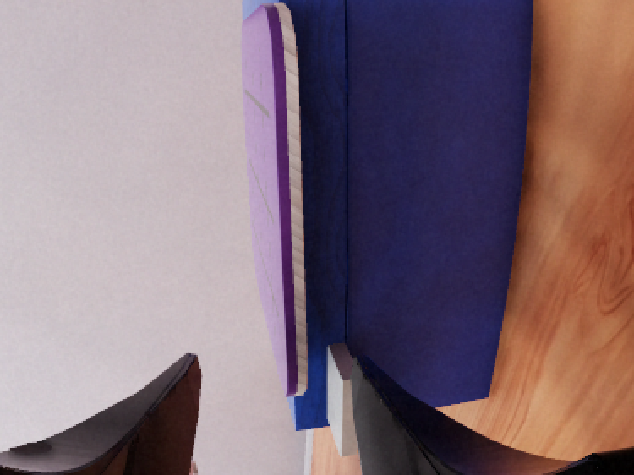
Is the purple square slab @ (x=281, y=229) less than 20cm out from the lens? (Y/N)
Y

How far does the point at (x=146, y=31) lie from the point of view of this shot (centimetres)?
About 41.5cm from the camera.

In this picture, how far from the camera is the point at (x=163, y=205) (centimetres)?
About 52.5cm.

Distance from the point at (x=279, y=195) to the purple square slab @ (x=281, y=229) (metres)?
It's about 0.009m.

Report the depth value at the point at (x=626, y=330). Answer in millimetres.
It's roughly 130mm from the lens.

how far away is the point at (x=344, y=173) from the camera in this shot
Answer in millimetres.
It's roughly 164mm from the lens.

